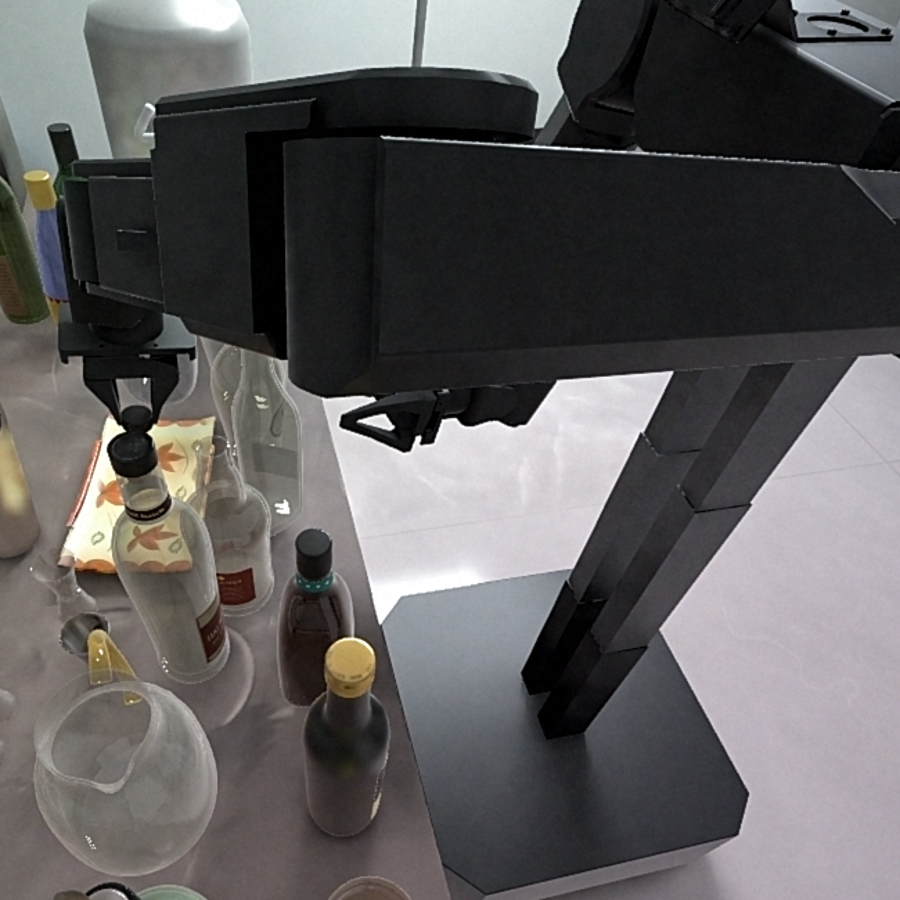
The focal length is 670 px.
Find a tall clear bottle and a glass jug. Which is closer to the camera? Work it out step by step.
Tall clear bottle: at (183, 633), depth ≈ 60.1 cm
Glass jug: at (151, 802), depth ≈ 48.2 cm
Compare the depths: 48.2 < 60.1
Closer to the camera: glass jug
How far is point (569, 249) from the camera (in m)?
0.235
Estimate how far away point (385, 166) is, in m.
0.202
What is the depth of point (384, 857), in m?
0.583
